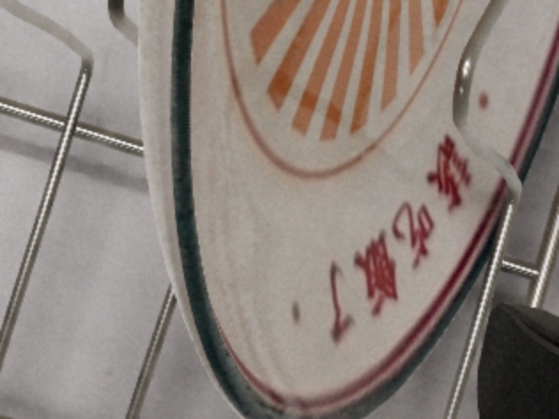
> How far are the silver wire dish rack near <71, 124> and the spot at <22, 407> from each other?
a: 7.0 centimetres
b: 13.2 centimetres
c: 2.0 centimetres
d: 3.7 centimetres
a
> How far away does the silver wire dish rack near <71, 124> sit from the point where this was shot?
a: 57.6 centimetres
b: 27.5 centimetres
b
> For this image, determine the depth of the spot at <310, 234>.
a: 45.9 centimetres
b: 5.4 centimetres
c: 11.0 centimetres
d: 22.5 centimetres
d
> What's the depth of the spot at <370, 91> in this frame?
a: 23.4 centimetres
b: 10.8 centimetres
a
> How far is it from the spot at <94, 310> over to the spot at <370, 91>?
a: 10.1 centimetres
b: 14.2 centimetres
a
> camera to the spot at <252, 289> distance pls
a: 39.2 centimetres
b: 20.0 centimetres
b
